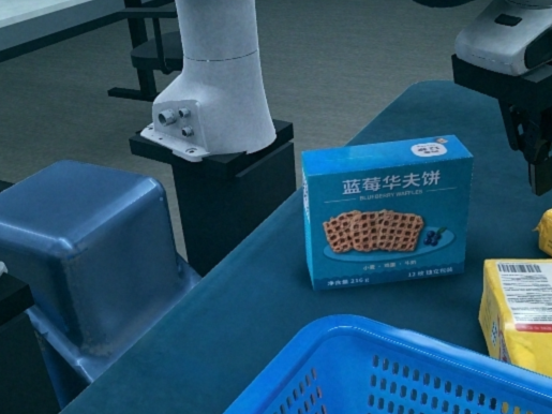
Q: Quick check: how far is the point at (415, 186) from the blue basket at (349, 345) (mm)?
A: 214
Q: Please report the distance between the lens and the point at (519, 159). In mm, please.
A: 887
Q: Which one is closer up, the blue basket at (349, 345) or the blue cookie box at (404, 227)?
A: blue basket
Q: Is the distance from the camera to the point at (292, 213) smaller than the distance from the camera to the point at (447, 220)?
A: no
